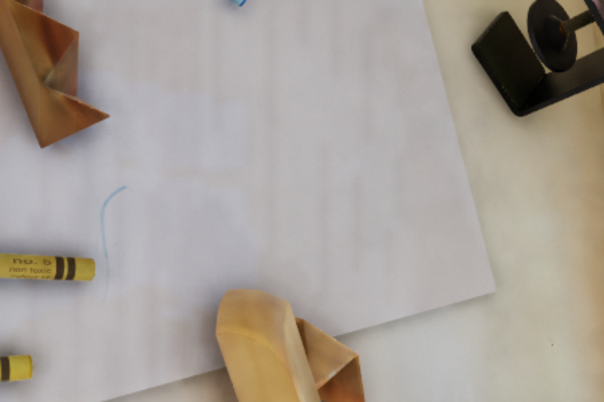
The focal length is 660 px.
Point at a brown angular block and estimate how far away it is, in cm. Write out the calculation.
Position in the image: (26, 40)
Edges: (10, 74), (78, 47)
Span in the image = sqrt((78 - 10)^2 + (74 - 47)^2) = 73 px
Real span ≈ 2.6 cm
Distance = focal length * real span / span in the image = 660 * 2.6 / 73 = 23.5 cm
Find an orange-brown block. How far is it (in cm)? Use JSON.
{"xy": [344, 383], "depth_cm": 27.3}
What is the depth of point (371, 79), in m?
0.333
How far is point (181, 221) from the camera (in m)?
0.261
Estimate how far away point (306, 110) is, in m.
0.306
